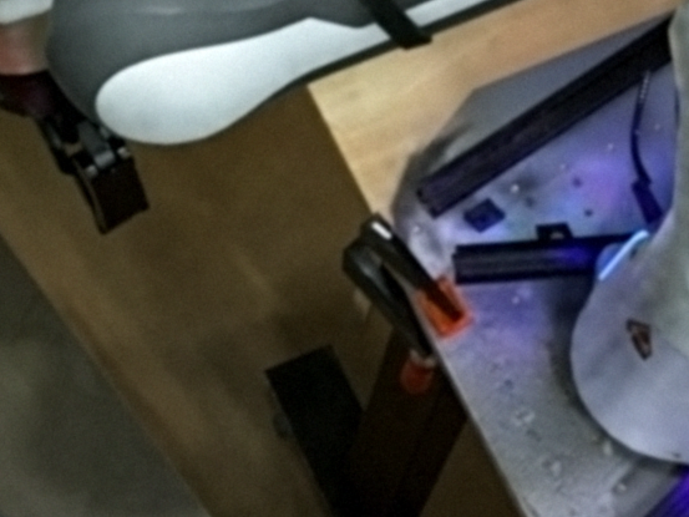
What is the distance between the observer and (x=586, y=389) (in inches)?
56.50

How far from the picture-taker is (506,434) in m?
1.460

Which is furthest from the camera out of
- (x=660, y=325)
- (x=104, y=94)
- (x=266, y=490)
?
(x=266, y=490)

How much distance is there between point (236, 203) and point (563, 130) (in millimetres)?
918

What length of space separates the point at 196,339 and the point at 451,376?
89.8 centimetres

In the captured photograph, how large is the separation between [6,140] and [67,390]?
43.67 inches

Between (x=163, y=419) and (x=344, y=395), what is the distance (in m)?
0.212

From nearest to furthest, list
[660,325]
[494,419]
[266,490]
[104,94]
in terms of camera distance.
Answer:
[104,94] → [660,325] → [494,419] → [266,490]

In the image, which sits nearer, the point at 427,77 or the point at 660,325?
the point at 660,325

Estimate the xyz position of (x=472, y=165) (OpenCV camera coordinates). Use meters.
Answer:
(0.093, -0.068, 1.510)

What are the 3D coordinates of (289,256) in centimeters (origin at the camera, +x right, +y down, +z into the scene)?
(-6.3, -0.3, 239.1)

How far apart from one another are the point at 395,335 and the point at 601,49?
0.318 m

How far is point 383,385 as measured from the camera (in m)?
1.857

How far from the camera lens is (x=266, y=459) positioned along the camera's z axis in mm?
2294

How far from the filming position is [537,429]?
4.804 feet

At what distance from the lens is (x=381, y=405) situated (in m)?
1.889

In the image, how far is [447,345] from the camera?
1.481 meters

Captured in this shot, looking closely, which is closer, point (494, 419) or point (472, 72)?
point (494, 419)

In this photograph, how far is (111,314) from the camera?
2340 millimetres

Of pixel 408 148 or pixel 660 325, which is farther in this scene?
pixel 408 148

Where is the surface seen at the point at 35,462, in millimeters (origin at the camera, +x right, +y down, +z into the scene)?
(-198, 131, 1323)

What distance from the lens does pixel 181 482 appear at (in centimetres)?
132.9

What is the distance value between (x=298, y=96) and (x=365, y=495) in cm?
58.0
